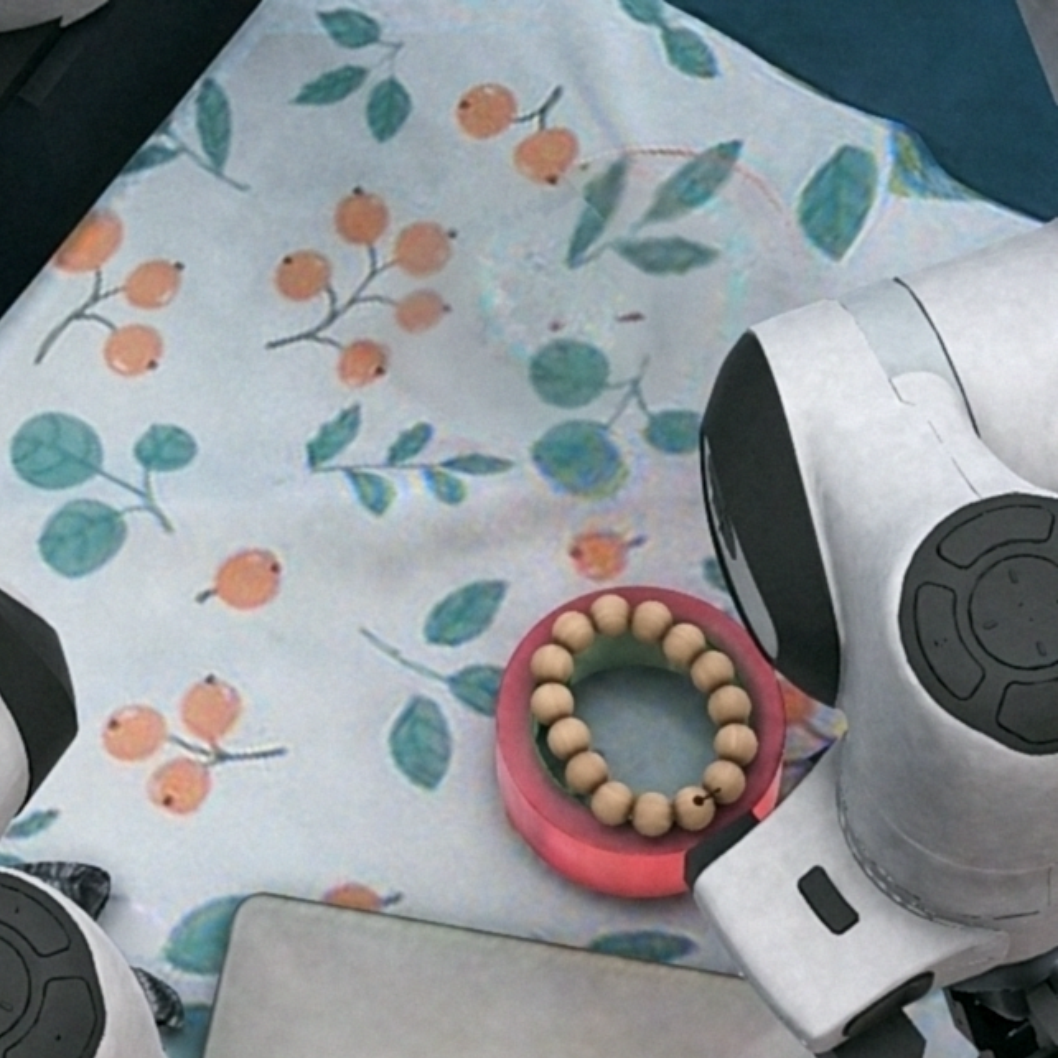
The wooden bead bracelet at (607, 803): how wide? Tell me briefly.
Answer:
The estimated width of the wooden bead bracelet at (607, 803) is 0.2 feet.
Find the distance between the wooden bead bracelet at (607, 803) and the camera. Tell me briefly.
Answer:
The distance between the lens and the wooden bead bracelet at (607, 803) is 5.3 feet.
